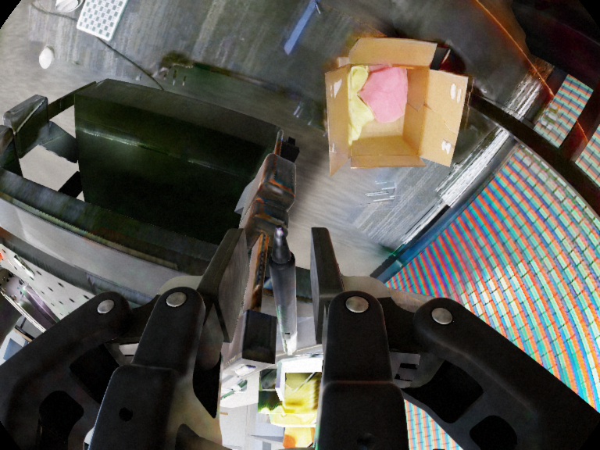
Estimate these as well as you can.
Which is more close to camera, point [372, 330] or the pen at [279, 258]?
Point [372, 330]
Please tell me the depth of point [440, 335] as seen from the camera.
About 3.9 cm
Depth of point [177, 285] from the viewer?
About 6.2 cm
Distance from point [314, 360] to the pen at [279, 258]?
About 15.8 cm
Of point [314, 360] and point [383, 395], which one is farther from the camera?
Point [314, 360]
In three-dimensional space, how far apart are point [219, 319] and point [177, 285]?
About 1.5 cm
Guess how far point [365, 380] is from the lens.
About 3.2 cm
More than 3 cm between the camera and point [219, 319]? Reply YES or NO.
YES
